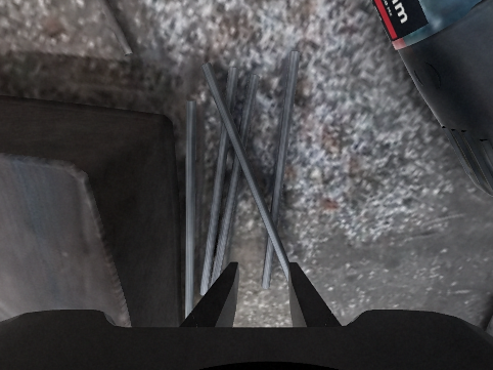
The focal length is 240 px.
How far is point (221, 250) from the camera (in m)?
0.16
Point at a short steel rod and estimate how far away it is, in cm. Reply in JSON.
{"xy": [294, 58], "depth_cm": 13.3}
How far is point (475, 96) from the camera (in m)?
0.09
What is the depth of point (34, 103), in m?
0.13
